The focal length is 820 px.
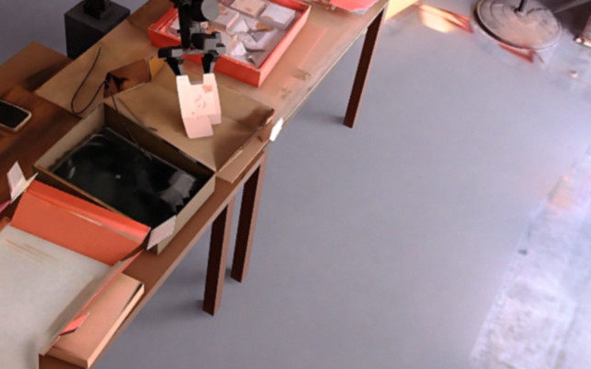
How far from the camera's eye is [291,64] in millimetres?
2440

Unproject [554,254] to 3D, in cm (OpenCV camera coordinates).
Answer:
(96.7, 26.0, 305.2)

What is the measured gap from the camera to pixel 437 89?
3575 millimetres

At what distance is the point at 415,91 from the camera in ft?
11.629

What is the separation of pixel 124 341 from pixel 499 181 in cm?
159.9

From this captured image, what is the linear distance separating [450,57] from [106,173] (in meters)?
2.186

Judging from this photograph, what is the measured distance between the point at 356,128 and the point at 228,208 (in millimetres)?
1188

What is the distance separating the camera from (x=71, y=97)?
87.05 inches

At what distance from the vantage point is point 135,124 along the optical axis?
6.775ft

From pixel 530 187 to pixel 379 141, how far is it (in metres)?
0.628

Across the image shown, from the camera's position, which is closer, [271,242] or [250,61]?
[250,61]

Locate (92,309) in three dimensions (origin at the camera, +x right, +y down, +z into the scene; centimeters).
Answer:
(-43.1, 26.6, 175.1)

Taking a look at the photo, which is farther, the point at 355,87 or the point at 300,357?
the point at 355,87

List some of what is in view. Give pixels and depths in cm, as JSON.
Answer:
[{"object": "white rectangular sheet", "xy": [49, 274], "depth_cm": 179.1}, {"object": "flattened small box", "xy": [192, 108], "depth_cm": 211.1}, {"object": "white small box", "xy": [284, 17], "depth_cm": 249.3}]

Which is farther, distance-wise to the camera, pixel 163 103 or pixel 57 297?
pixel 163 103

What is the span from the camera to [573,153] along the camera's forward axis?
3433 millimetres

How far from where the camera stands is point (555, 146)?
11.307ft

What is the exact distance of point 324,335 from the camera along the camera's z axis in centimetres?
267.9
